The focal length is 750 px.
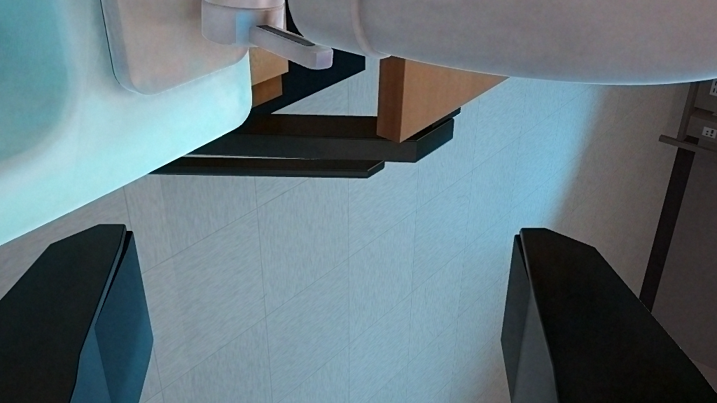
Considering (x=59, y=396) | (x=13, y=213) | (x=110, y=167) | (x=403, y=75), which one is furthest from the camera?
(x=403, y=75)

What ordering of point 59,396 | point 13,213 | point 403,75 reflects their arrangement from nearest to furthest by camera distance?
point 59,396 → point 13,213 → point 403,75

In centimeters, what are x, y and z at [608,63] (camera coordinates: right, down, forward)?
(3.0, -1.7, 9.1)

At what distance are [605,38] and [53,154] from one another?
18.6 centimetres

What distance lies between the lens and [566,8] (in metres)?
0.087

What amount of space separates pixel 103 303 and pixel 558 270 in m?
0.058

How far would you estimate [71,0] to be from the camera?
21.6 centimetres

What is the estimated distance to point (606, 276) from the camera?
3.79 inches

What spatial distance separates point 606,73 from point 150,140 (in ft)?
0.632

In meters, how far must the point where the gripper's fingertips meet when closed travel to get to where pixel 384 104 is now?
0.281

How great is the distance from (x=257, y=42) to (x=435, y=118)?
206mm

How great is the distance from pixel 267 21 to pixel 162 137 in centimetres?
6.5

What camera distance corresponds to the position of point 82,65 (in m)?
0.226

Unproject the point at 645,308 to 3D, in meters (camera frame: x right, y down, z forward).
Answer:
(0.035, 0.013, 0.090)

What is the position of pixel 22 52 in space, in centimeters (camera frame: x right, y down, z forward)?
(-10.6, -4.7, 23.7)

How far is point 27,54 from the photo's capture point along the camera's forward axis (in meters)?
0.236

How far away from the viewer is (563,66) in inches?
3.61

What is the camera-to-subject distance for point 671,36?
0.090m

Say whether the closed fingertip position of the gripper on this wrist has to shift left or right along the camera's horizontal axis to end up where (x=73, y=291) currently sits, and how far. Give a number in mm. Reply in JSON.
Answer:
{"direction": "left", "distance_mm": 31}

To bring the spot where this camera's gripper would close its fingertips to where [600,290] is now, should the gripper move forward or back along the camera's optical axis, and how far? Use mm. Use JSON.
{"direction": "back", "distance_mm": 20}

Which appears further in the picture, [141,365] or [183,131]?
[183,131]

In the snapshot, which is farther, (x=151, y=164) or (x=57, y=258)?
(x=151, y=164)

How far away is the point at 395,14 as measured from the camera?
0.303ft

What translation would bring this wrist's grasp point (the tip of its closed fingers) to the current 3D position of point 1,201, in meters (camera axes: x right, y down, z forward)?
(-0.100, -0.014, 0.107)

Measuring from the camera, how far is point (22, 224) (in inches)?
8.99

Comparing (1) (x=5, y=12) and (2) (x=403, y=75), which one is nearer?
(1) (x=5, y=12)
